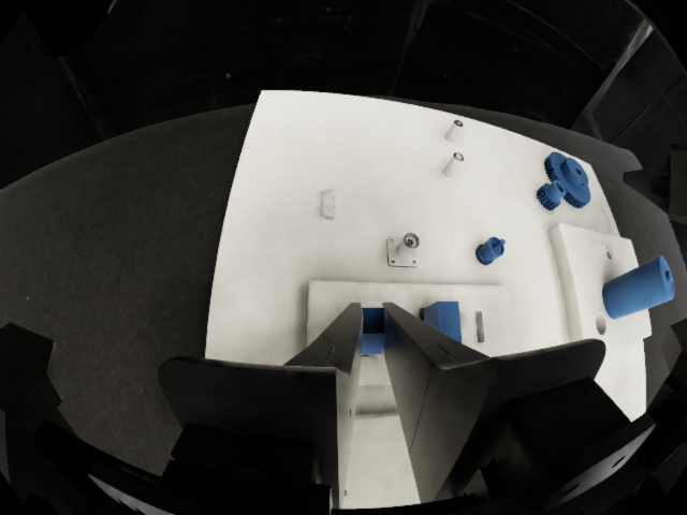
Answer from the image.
From the fingertips, the distance to the small blue connector at (486, 251) comes to 4 inches.
Measured left/right from the fingertips, the large blue gear at (567, 168) sits 8 inches right.
For alignment with the small blue gear at (545, 192), the direction of travel is right.
By my estimate, the small blue gear at (545, 192) is 7 inches from the camera.
Looking down the gripper's axis, the fingertips are behind the large blue gear at (567, 168) by 4 inches.
